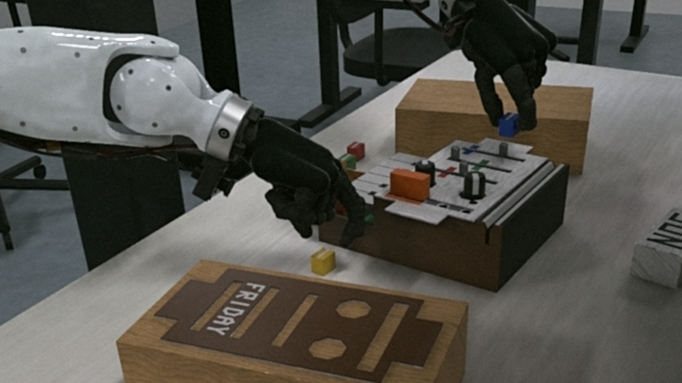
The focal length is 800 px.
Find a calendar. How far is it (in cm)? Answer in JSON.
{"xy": [680, 236], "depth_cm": 87.5}
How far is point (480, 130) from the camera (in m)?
1.132
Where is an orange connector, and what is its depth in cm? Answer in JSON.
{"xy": [398, 186], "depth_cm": 88.6}
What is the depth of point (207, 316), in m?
0.705
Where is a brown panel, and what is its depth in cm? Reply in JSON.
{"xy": [320, 322], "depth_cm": 68.3}
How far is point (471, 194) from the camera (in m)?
0.877
